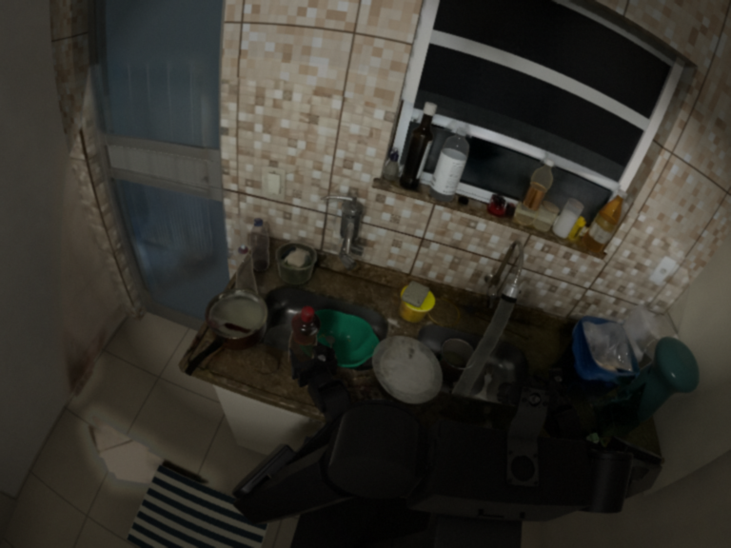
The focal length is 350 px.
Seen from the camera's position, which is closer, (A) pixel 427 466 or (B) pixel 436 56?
(A) pixel 427 466

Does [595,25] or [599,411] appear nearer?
[595,25]

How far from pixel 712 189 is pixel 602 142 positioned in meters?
0.455

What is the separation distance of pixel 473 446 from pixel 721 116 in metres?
1.162

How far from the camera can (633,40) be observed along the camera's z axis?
1.996 ft

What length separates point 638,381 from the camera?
93.2cm

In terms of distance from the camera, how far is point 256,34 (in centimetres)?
77.1

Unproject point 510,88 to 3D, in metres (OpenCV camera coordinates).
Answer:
(0.401, -0.514, 0.820)

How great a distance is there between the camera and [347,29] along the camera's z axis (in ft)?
2.418

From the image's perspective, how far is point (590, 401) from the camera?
100.0 cm

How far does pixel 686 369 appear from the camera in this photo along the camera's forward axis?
758 millimetres

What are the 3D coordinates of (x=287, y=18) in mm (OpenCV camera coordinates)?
(-203, -668, 733)

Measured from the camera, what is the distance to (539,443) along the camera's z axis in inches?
17.00

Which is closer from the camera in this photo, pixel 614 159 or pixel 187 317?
pixel 614 159

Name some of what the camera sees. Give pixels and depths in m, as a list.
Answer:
- filter tap (351,214): 1.025 m
- dark green container (655,390): 0.856 m
- dark brown bottle (406,178): 0.995 m
- clear bottle (257,253): 1.134 m
- translucent white plate (401,373): 0.961 m

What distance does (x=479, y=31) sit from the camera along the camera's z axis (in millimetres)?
739

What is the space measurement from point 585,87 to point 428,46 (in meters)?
0.455

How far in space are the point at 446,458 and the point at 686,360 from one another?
3.364 ft
